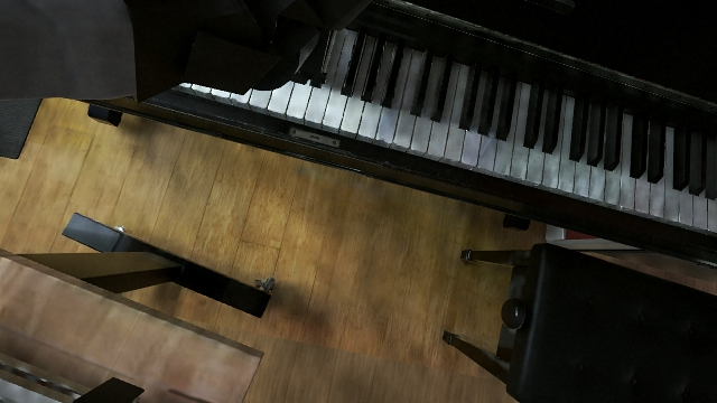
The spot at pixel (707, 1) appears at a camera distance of 37.0 centimetres.
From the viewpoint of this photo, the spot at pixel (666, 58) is 40.5 centimetres away.
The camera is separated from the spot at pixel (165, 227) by 107.1 centimetres.
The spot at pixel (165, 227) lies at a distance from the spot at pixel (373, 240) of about 69.3 centimetres.
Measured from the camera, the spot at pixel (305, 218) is 114.0 centimetres away.
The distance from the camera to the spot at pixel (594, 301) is 73.1 centimetres.
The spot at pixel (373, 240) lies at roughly 116.3 centimetres from the camera.
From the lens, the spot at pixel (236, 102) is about 41.5 centimetres away.
